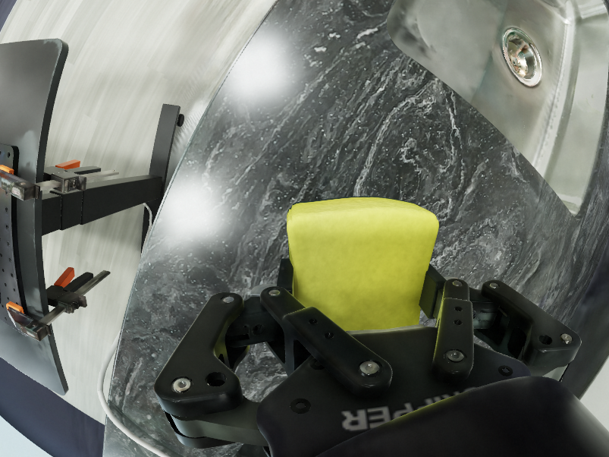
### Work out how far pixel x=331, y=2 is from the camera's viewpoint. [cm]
18.1 cm

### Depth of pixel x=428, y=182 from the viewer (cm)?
22.5 cm

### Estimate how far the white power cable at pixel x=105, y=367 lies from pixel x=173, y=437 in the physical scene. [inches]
4.9 in

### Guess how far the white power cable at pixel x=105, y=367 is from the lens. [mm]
278 mm

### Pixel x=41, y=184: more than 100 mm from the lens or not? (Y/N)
Y

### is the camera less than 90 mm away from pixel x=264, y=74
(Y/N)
N

